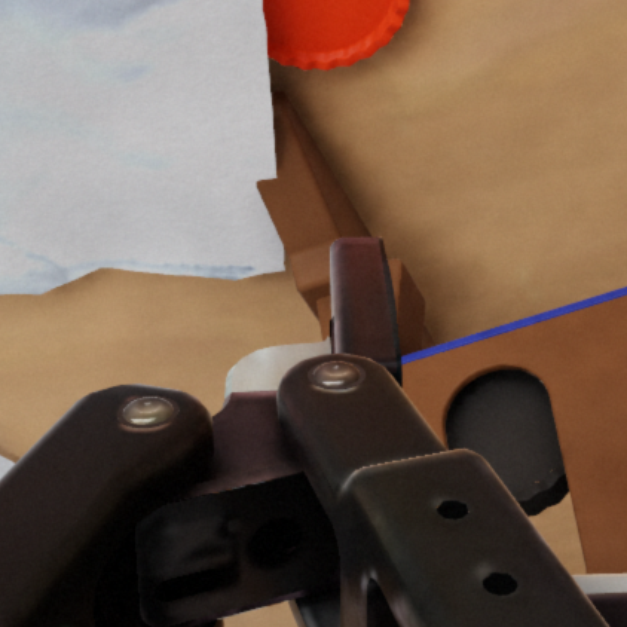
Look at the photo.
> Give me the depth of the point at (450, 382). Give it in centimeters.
22.2 centimeters
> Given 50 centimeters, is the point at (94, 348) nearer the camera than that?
Yes
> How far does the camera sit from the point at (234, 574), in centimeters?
12.0 centimeters
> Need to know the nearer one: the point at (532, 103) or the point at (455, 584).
The point at (455, 584)
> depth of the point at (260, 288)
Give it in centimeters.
28.2 centimeters
